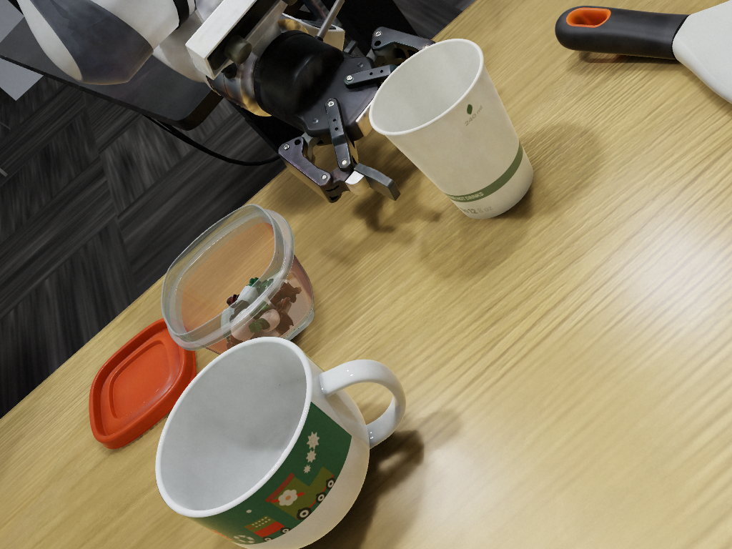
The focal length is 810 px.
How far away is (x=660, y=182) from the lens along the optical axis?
0.528 meters

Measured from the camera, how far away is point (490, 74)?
71.1cm

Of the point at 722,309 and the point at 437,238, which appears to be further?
the point at 437,238

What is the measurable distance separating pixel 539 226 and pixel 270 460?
0.810 feet

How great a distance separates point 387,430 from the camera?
511mm

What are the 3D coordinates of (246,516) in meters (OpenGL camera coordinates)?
(-0.067, -0.134, -0.453)

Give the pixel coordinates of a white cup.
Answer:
(456, 94)

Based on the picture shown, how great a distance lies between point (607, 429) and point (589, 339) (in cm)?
6.2

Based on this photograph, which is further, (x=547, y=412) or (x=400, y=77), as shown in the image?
(x=400, y=77)

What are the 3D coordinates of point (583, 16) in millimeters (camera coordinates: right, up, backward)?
(169, 200, -632)

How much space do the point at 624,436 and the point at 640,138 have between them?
22.6 centimetres

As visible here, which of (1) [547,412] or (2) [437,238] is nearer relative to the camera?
(1) [547,412]

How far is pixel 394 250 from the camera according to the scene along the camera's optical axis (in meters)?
0.641

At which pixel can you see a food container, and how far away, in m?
(289, 285), 0.607 m

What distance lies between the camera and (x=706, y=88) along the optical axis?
0.554 m

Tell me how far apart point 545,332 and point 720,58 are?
219 millimetres

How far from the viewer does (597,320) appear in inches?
19.36

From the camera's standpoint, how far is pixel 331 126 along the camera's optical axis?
641 millimetres

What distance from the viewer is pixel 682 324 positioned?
1.499 feet
